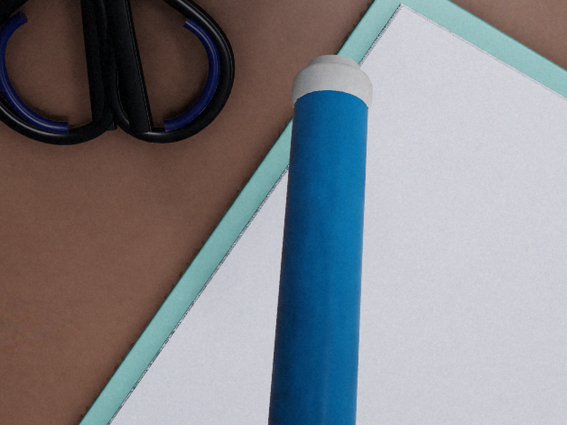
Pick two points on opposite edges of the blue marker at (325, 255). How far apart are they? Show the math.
Physical size: about 1.4 cm
Endpoints: (281, 253), (362, 257)
Apparent size = sqrt((362 - 281)^2 + (257 - 253)^2) = 81 px
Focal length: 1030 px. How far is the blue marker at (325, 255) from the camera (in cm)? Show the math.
Distance = focal length * physical size / apparent size = 1030 * 1.4 / 81 = 17.8 cm
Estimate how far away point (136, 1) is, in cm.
35.3
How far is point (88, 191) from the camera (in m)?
0.387
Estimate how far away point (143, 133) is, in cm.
37.1
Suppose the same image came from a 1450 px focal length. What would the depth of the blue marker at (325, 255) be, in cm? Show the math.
Distance = focal length * physical size / apparent size = 1450 * 1.4 / 81 = 25.1 cm
